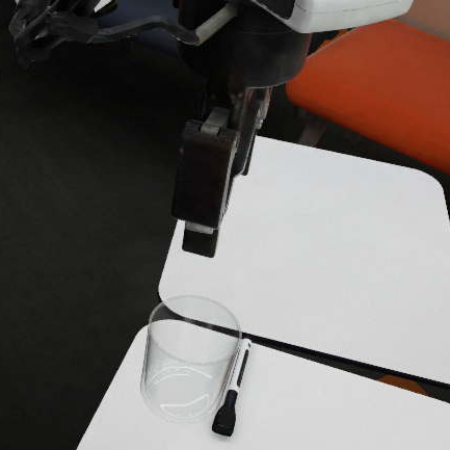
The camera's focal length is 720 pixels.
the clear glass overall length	5 in
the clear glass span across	3 in
